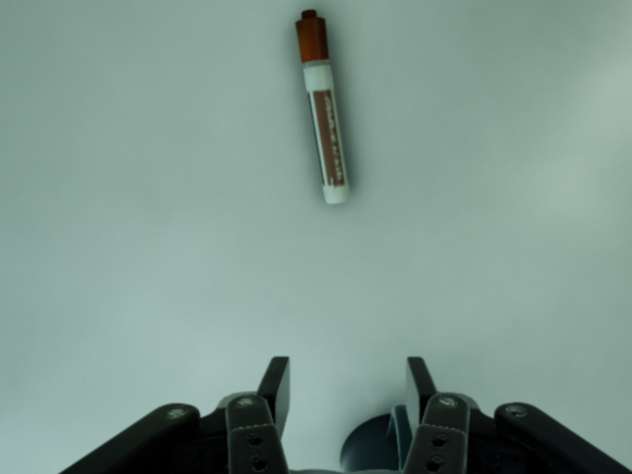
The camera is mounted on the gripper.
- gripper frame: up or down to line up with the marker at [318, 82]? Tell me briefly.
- It's up.
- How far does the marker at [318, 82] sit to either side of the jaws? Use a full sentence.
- The lateral offset of the marker at [318, 82] from the gripper fingertips is 0.019 m left.
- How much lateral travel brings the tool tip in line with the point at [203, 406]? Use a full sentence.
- To line the gripper up with the point at [203, 406], it needs to move 0.124 m left.
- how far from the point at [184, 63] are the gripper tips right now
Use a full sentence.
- The gap between the jaw tips and the point at [184, 63] is about 0.228 m.
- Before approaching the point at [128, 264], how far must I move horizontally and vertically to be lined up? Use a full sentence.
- Centering the claw on the point at [128, 264] means moving it 0.168 m left and 0.021 m up.
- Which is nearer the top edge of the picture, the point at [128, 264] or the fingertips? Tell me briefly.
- The point at [128, 264] is closer to the top edge than the fingertips.
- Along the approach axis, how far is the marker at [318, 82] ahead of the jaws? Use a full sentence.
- Depth-wise, along the approach, the marker at [318, 82] lies in front of the fingers by 0.106 m.
